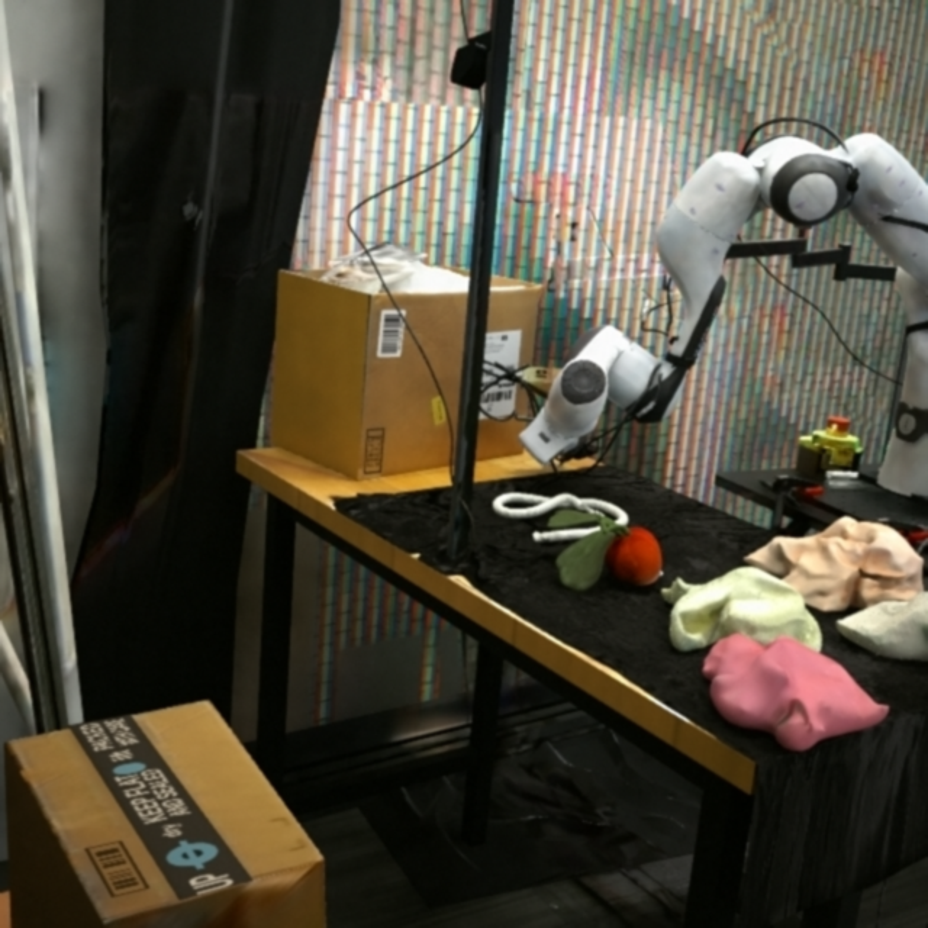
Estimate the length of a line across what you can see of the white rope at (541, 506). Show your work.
Real size ≈ 20.1 cm
Edges: (493, 504), (621, 511)
Size in pixels = √((621 − 493)² + (511 − 504)²) = 128 px
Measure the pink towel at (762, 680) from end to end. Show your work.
Real size ≈ 18.6 cm
Edges: (709, 654), (861, 730)
Size in pixels = √((861 − 709)² + (730 − 654)²) = 170 px
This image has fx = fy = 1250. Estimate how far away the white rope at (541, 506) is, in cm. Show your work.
Distance = focal length × real size ÷ size in pixels = 1250 × 20.1 ÷ 128 = 196.3 cm
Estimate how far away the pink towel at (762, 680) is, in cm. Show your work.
Distance = focal length × real size ÷ size in pixels = 1250 × 18.6 ÷ 170 = 136.8 cm
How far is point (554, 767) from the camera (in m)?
2.932
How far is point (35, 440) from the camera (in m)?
2.038
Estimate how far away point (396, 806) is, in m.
2.742
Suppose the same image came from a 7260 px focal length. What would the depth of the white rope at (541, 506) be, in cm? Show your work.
Distance = focal length × real size ÷ size in pixels = 7260 × 20.1 ÷ 128 = 1140.0 cm
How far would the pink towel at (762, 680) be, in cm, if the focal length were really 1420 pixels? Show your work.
Distance = focal length × real size ÷ size in pixels = 1420 × 18.6 ÷ 170 = 155.4 cm
